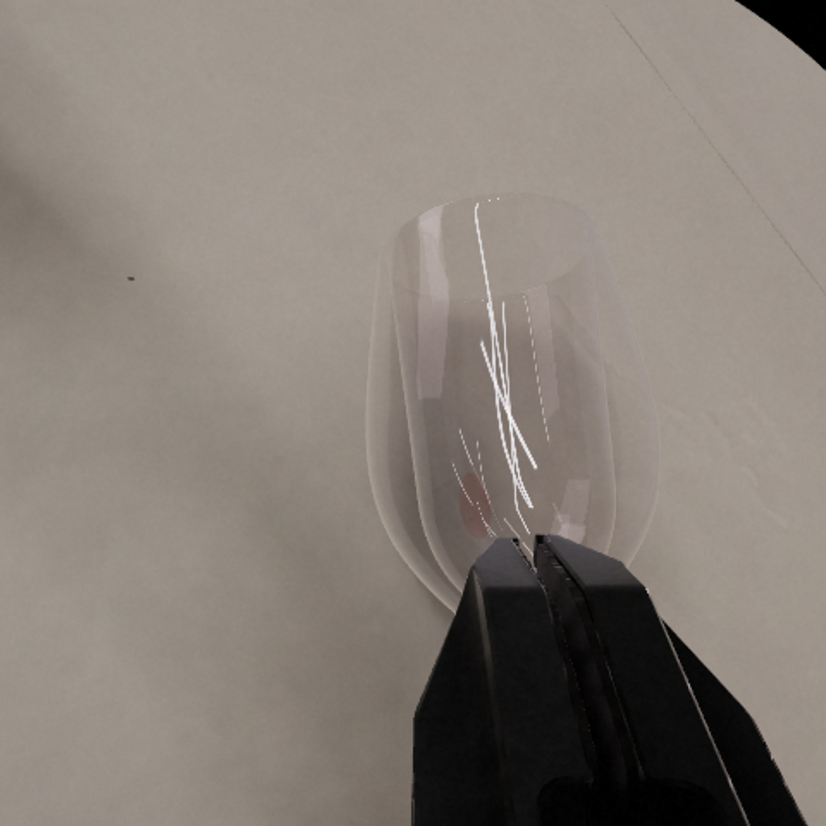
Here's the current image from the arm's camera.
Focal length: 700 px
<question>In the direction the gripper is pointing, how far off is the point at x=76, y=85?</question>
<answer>12.8 cm more.</answer>
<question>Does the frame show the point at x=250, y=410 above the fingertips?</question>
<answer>Yes.</answer>
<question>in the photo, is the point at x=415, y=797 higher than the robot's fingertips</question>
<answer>No.</answer>
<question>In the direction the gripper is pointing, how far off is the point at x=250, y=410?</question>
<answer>7.8 cm more.</answer>
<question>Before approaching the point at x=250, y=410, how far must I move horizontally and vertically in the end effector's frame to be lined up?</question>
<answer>Shift 6.3 cm to the left and 1.1 cm down.</answer>
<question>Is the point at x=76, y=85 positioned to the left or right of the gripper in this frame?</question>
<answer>Left, I think.</answer>
